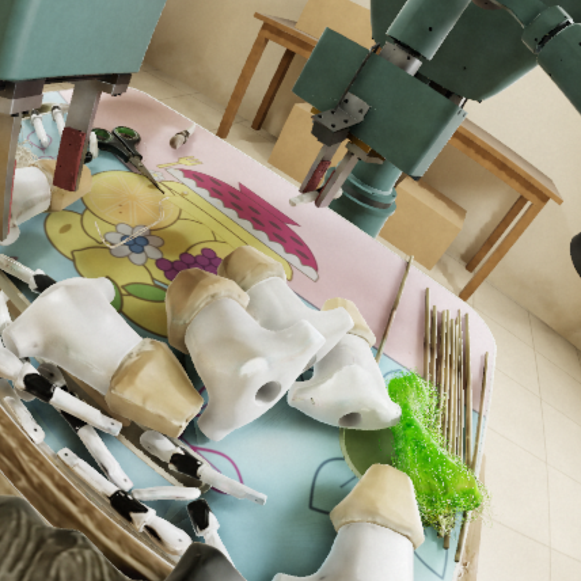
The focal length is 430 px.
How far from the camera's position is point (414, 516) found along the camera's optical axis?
0.644 ft

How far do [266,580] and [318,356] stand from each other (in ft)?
0.442

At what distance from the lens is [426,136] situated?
32.0 cm

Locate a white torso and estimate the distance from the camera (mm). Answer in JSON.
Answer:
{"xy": [239, 386], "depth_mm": 206}

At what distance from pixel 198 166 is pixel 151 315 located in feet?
0.739

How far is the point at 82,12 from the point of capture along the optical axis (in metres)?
0.143

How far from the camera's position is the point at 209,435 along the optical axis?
8.56 inches

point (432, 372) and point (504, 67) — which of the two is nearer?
point (432, 372)

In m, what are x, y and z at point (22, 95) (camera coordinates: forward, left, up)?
(0.136, 0.109, 0.076)

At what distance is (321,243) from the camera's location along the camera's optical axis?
16.84 inches

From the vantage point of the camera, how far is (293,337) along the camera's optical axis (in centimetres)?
21.9

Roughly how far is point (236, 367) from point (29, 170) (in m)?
0.221

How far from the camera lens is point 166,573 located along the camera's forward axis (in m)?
0.128

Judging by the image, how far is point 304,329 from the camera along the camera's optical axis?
0.220m

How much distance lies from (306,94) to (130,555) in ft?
1.256

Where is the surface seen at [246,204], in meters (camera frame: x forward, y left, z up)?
(0.425, 0.045, 0.086)

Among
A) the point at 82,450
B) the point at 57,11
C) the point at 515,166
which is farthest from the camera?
the point at 515,166

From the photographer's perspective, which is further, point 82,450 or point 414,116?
point 414,116
